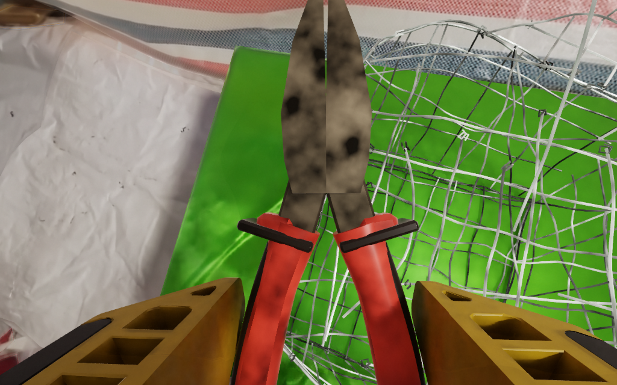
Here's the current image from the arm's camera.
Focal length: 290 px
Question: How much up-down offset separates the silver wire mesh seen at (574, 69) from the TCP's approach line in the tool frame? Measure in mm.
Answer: About 59 mm up.

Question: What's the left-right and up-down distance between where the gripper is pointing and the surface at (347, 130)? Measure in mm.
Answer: 5 mm right and 48 mm up in the gripper's own frame.

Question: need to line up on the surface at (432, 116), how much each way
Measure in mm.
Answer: Approximately 81 mm right and 22 mm up.

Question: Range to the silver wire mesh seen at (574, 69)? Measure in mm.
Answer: It's 157 mm away.

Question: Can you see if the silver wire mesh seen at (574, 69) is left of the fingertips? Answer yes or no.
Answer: no

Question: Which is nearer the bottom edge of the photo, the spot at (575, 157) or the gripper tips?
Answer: The gripper tips are closer to the bottom edge than the spot at (575, 157).

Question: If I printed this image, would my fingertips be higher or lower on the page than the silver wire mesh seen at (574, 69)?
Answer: In the image, the fingertips appear lower than the silver wire mesh seen at (574, 69).

